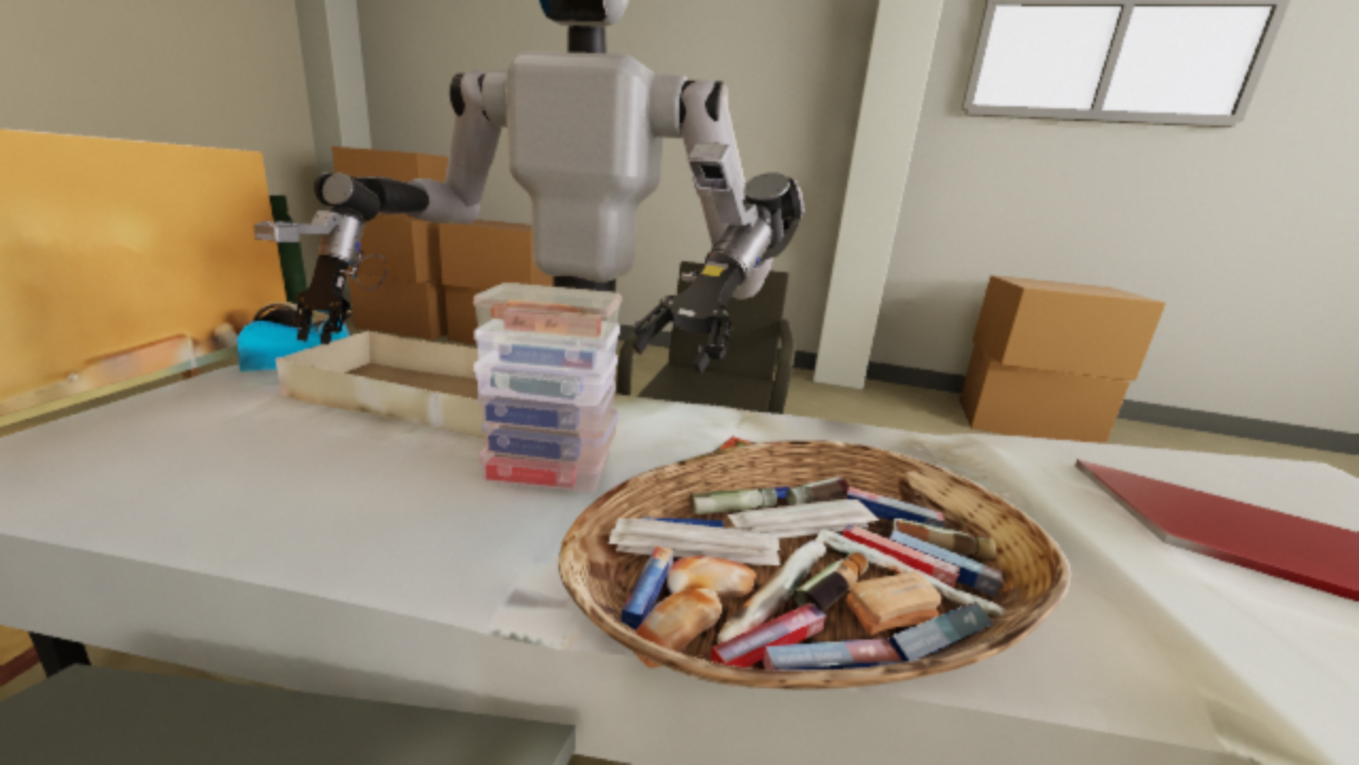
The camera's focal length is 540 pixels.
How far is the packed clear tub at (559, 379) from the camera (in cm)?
65.5
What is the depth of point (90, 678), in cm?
47.5
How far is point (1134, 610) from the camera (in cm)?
55.6
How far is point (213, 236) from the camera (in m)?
0.980
